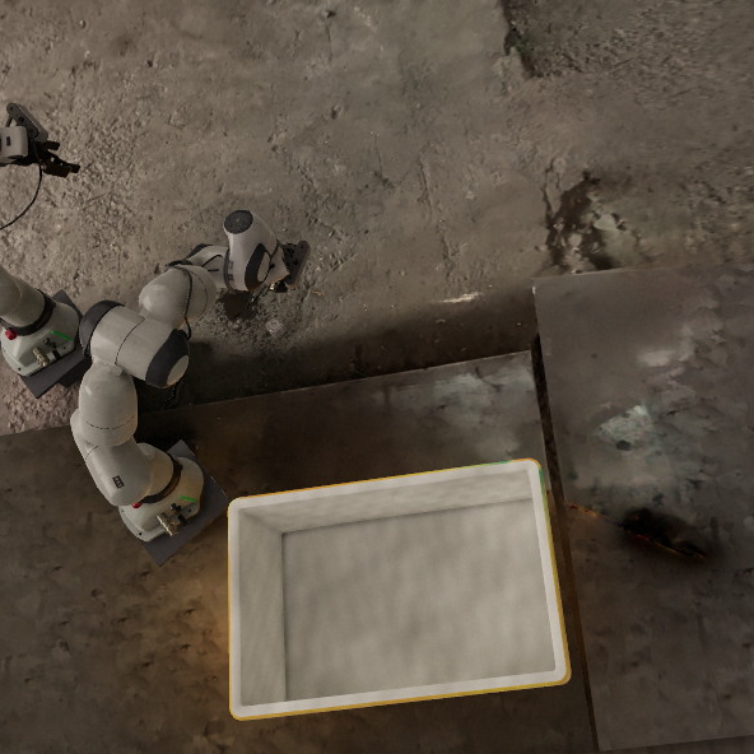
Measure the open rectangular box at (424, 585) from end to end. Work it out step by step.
Physical span: about 71.2 cm
Edge pixels: (229, 608), (556, 570)
Span in the image = sqrt((556 - 229)^2 + (608 - 570)^2) = 329 px
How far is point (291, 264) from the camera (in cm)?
219.5
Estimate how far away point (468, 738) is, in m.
2.115
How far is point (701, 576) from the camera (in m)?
2.166
